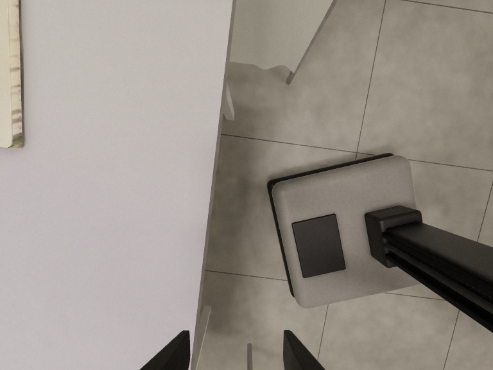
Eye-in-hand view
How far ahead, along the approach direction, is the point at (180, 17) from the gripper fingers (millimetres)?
67
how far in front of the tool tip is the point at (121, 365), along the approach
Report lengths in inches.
2.6
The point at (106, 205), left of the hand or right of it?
left
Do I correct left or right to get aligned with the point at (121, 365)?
left
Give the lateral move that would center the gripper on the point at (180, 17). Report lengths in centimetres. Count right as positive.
-3.9
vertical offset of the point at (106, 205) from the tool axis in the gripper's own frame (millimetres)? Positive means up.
46
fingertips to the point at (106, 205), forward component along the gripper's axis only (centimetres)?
6.6
